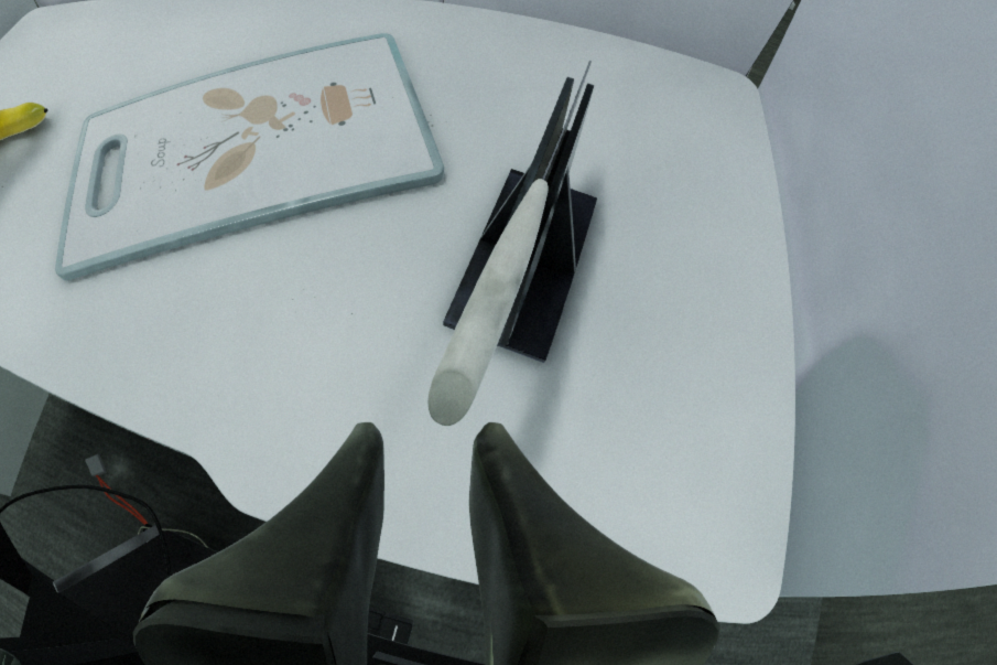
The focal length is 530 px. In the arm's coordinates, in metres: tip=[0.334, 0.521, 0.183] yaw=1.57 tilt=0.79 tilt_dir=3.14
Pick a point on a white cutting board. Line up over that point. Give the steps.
White cutting board: at (213, 185)
Where the gripper would land: (435, 521)
Offset right in the picture ≈ -0.199 m
Offset up in the picture ≈ 0.268 m
Picture right, in the arm's axes = (cos(yaw), sin(yaw)) = (cos(1.57), sin(1.57)) = (0.001, 1.000)
Picture up, in the arm's axes = (-sin(yaw), cos(yaw)) = (-1.000, 0.001)
Move = offset right · picture right + offset up · picture up = -0.199 · (0.001, 1.000) + 0.268 · (-1.000, 0.001) = (-0.268, -0.199) m
Goal = tip + move = (0.334, 0.521) + (-0.268, -0.199) = (0.066, 0.322) m
Distance to move = √((-0.268)² + (-0.199)²) = 0.334 m
Lined up before moving (within 0.02 m)? 0.334 ≥ 0.02, so no
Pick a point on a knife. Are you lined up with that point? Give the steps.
Knife: at (473, 364)
Where the gripper would land: (435, 521)
Offset right in the picture ≈ 0.015 m
Offset up in the picture ≈ 0.051 m
Picture right, in the arm's axes = (cos(yaw), sin(yaw)) = (cos(1.57), sin(1.57)) = (0.001, 1.000)
Picture up, in the arm's axes = (-sin(yaw), cos(yaw)) = (-1.000, 0.001)
Move = offset right · picture right + offset up · picture up = 0.015 · (0.001, 1.000) + 0.051 · (-1.000, 0.001) = (-0.051, 0.015) m
Goal = tip + move = (0.334, 0.521) + (-0.051, 0.015) = (0.283, 0.536) m
Distance to move = √((-0.051)² + 0.015²) = 0.053 m
Lined up (within 0.02 m)? 0.053 ≥ 0.02, so no
